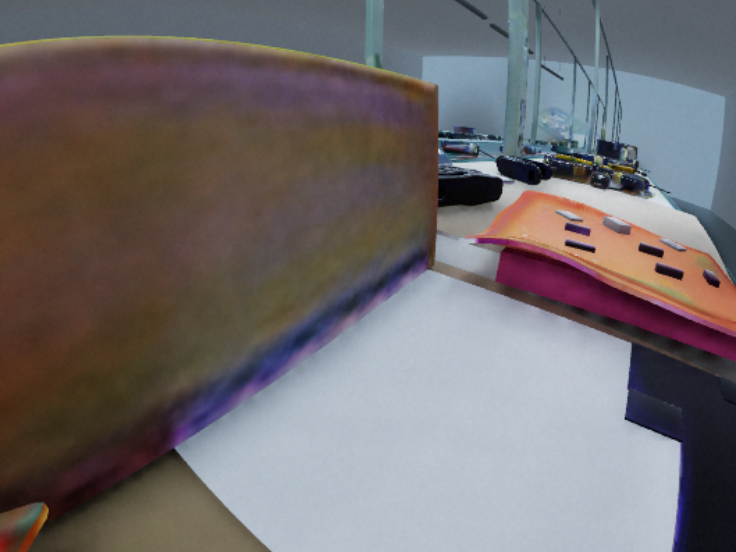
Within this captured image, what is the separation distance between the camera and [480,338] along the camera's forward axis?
122 mm

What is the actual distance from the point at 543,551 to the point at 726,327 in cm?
11.8

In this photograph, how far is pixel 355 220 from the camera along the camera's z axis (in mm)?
112

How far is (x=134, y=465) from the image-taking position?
6.1 cm

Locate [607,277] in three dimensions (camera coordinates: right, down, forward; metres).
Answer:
(0.090, 0.000, 0.124)

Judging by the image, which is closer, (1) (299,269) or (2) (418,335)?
(1) (299,269)

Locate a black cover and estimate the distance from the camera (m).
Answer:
[486, 187], 0.308 m

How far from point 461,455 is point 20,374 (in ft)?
0.284

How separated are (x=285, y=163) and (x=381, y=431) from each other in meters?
0.065

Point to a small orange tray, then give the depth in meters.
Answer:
(587, 264), 0.131 meters

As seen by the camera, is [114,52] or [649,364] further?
[649,364]

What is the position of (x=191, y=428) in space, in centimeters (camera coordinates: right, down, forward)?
(-3.9, 3.4, 7.3)

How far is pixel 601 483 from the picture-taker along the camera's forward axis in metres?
0.067

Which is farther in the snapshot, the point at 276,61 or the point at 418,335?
the point at 418,335

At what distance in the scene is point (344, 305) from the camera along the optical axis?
0.117 m

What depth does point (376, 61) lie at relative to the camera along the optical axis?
105.3 centimetres

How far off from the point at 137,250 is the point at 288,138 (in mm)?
43

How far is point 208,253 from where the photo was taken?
6.9cm

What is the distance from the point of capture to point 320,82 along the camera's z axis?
85 mm
